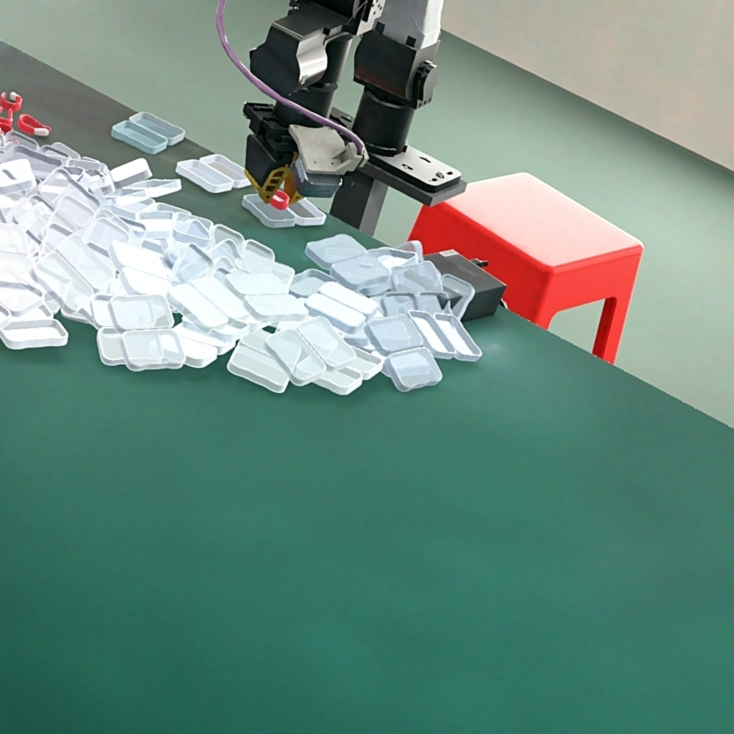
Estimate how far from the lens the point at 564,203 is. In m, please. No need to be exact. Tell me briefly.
Around 3.7 m.
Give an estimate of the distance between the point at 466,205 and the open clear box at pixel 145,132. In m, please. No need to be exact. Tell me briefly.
About 0.9 m.
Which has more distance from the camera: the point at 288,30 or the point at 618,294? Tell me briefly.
the point at 618,294
